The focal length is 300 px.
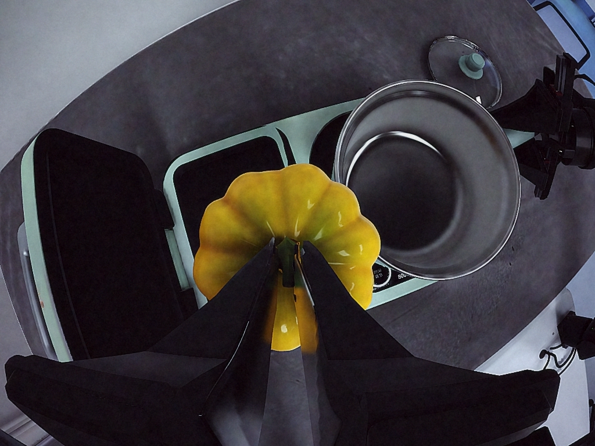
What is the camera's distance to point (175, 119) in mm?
421

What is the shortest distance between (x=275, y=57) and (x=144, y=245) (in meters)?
0.348

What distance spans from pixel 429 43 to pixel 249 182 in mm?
511

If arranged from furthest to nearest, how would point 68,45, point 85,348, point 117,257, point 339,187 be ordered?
1. point 68,45
2. point 117,257
3. point 85,348
4. point 339,187

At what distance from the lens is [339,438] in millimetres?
39

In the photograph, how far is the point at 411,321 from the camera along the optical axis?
0.400m

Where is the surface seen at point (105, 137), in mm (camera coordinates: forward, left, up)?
(420, 327, 145)

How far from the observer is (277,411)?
1.279 ft

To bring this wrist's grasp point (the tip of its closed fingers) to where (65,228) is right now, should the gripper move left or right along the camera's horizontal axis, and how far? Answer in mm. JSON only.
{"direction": "left", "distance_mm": 185}

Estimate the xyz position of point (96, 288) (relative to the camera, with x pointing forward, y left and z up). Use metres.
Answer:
(0.206, 0.168, -0.055)

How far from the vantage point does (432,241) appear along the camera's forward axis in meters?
0.284

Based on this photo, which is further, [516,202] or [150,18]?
[150,18]

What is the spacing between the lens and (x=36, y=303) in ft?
0.591

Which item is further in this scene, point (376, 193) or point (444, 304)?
point (444, 304)

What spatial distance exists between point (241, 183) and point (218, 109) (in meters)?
0.359

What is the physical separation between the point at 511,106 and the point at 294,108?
0.298 metres

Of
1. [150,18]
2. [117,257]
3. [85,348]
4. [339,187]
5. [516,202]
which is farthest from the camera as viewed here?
[150,18]

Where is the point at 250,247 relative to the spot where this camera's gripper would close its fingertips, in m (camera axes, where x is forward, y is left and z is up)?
(0.006, 0.014, 0.004)

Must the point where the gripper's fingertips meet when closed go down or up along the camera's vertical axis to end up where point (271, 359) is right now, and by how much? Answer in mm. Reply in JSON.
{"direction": "down", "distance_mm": 184}

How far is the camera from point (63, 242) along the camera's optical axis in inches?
7.29

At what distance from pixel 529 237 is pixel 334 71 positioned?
43.5cm

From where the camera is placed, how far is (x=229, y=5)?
43.8 centimetres

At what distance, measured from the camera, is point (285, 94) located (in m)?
0.423

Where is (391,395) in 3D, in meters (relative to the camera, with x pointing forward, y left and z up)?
(0.026, -0.010, -0.018)

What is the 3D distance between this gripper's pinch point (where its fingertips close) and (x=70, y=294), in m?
0.191

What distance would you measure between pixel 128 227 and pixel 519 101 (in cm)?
40.6
